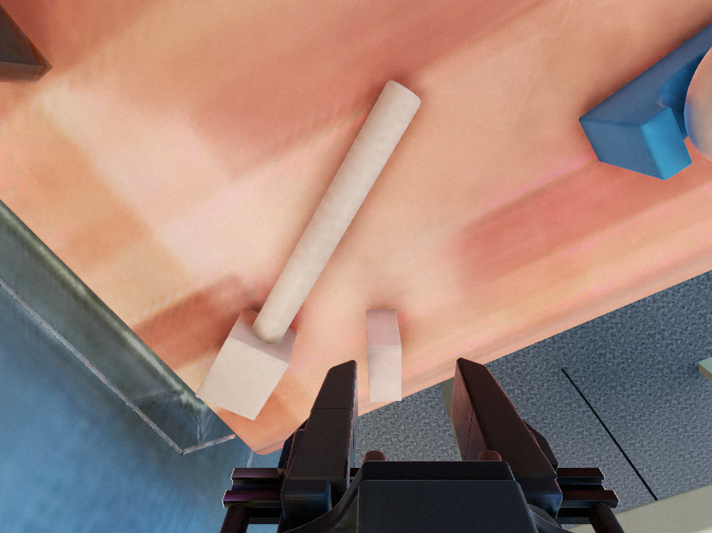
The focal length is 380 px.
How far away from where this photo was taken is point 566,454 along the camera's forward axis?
95.5 cm

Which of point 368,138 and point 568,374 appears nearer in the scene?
point 368,138

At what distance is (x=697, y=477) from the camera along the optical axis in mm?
987

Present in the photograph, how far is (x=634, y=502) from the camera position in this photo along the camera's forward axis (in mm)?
1030

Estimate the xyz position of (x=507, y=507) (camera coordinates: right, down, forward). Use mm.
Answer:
(24, 38, 59)

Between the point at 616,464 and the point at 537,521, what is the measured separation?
47.31 inches

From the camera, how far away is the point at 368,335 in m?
0.154

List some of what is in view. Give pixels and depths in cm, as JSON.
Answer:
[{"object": "white block", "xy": [377, 324], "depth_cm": 16.1}, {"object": "beige wooden toy", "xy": [232, 373], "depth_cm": 15.3}]

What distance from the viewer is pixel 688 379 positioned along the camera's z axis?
2.789 feet

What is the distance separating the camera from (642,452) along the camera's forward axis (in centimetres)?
94.9

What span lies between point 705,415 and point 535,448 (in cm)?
118.0

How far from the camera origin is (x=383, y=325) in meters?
0.160

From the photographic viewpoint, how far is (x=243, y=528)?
9.1 centimetres

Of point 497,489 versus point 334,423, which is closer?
point 497,489

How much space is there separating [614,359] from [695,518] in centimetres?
74.8

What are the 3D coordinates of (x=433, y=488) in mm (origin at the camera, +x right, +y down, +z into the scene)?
(13, 37, 62)

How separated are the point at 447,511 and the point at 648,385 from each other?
106.8 centimetres
